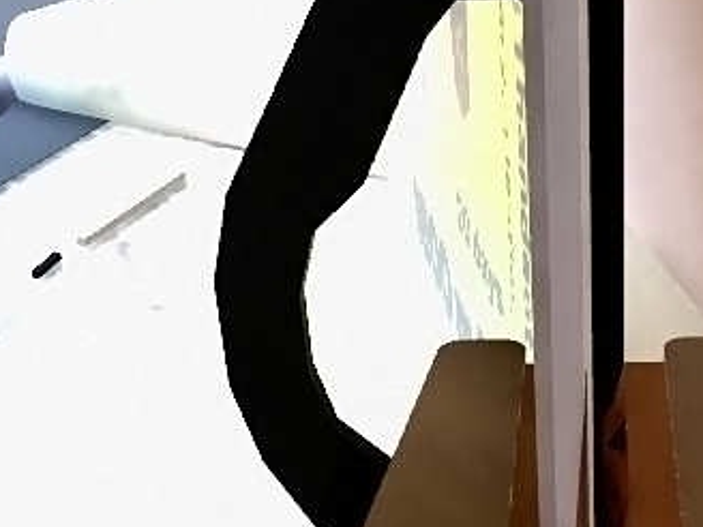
Find the distance between the surface at (217, 86) and the camera.
Options: 0.392 m | 0.242 m | 0.634 m
0.392 m
Kindly provide the distance between the surface at (667, 219) and the surface at (61, 58).
Options: 0.325 m | 0.230 m
0.230 m
Seen from the camera, which is farther off, the surface at (61, 58) or the surface at (674, 211)?
Options: the surface at (674, 211) | the surface at (61, 58)
the surface at (61, 58)
Which is the closer of the two, the surface at (217, 43) or the surface at (667, 219)?
Options: the surface at (217, 43) | the surface at (667, 219)
the surface at (667, 219)
Camera-to-surface at (676, 176) range?
Options: 0.112 m | 0.228 m
0.228 m
Find the depth of the surface at (515, 397).
Options: 0.034 m | 0.059 m
0.059 m
